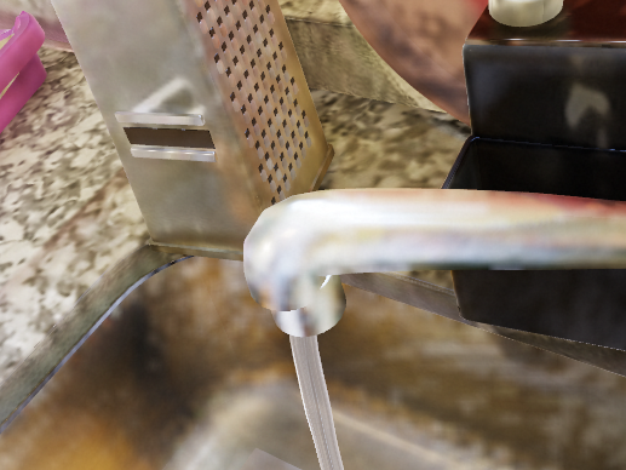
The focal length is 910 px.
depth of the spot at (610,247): 27 cm
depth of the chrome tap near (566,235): 26 cm
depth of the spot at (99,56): 39 cm
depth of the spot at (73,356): 47 cm
